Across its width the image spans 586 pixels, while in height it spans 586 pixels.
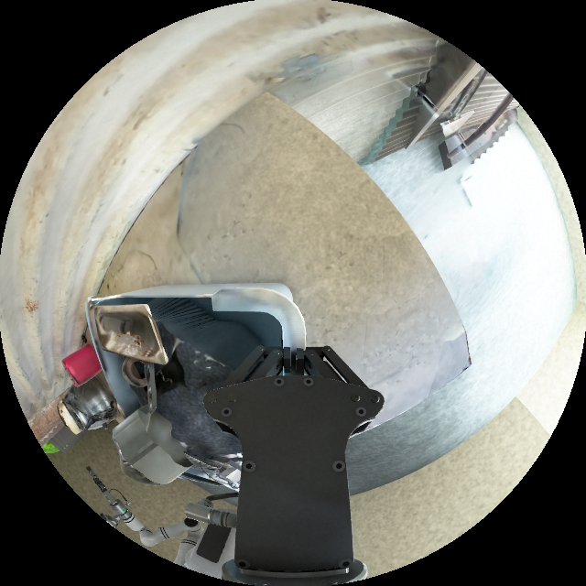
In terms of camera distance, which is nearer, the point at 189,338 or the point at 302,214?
the point at 189,338

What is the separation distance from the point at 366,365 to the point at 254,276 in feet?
0.618

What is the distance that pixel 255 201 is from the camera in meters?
0.222

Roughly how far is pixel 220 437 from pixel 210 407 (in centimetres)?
16.6

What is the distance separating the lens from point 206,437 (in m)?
0.185

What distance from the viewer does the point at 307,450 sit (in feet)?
0.218

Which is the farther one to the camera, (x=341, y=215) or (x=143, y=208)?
(x=143, y=208)

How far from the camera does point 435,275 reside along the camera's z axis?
0.690 feet

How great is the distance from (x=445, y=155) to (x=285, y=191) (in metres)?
1.381

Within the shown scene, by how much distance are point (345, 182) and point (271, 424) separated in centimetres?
23.3

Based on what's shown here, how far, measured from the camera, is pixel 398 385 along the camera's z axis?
0.827 ft

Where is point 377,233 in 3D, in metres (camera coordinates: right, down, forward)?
(0.096, -0.068, 0.211)

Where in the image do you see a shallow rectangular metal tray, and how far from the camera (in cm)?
(112, 324), 16.2 cm

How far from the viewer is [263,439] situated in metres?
0.070

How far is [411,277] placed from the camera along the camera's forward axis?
0.710 ft

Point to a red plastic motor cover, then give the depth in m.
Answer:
(78, 366), 0.292 m

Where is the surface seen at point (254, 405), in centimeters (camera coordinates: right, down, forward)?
(-1.8, 5.3, 8.5)

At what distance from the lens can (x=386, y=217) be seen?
0.673 ft

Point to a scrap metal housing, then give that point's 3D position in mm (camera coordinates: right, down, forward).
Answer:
(148, 446), at (-142, 151, 123)

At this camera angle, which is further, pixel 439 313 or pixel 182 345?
pixel 439 313
